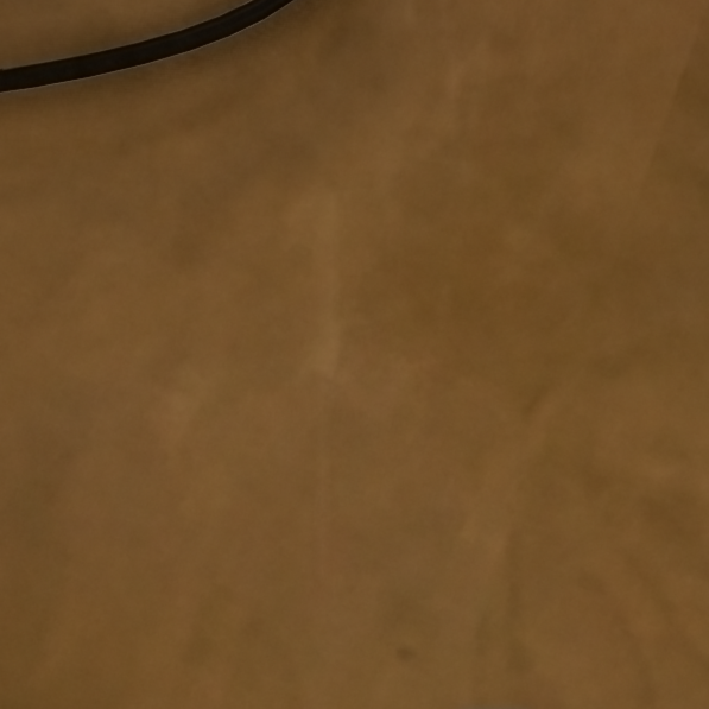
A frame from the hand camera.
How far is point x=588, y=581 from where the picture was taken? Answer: 0.168 meters
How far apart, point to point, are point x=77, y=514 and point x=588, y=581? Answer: 0.099 meters
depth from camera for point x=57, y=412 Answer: 0.176 meters
